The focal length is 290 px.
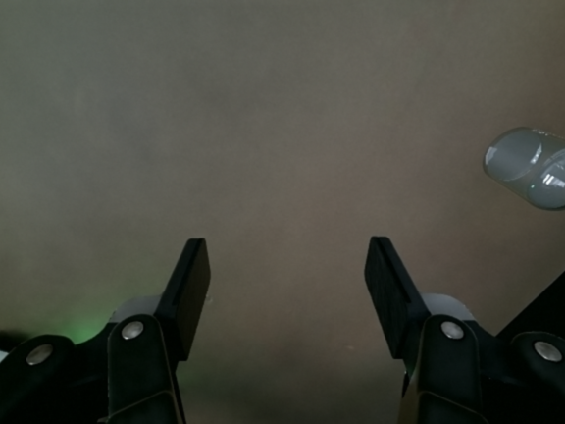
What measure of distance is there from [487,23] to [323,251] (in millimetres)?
251

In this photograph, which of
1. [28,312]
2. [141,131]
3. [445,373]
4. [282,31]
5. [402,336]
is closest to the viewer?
[445,373]

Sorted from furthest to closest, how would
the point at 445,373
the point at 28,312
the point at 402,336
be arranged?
the point at 28,312, the point at 402,336, the point at 445,373

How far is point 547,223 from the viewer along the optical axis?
32.9cm

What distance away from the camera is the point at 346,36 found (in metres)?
0.233

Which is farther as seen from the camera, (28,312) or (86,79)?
(28,312)

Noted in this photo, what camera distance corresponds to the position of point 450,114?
26.6 centimetres

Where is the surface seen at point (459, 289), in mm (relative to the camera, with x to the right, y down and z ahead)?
(228, 99, 377)

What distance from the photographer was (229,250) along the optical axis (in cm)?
33.6

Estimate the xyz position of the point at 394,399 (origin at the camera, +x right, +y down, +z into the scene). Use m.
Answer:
(0.195, 0.326, 0.507)

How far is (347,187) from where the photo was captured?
0.985 ft

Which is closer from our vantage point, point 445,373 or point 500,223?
point 445,373

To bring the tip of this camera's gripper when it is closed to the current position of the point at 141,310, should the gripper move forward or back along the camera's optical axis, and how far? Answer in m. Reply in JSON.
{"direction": "back", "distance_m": 0.039}

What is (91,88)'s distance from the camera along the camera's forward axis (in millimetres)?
247

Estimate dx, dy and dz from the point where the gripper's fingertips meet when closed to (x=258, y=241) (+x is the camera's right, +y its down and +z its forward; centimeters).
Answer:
(-2.9, 1.9, 21.0)

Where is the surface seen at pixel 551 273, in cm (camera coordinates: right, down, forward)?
(33.6, 7.7, 36.7)

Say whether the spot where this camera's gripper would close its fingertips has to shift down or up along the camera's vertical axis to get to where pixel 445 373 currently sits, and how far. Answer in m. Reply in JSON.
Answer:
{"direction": "down", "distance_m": 0.020}

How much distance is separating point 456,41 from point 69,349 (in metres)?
0.306

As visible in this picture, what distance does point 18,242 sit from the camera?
0.323 m

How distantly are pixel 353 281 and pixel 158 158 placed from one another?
264 millimetres

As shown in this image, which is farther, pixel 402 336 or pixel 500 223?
pixel 500 223

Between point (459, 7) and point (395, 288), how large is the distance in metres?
0.248

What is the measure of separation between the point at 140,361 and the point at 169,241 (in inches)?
11.06

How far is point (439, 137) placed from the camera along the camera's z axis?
276 millimetres

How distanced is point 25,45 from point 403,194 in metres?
0.357

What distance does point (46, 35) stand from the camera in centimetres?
22.7

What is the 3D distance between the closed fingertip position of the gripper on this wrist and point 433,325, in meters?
0.062
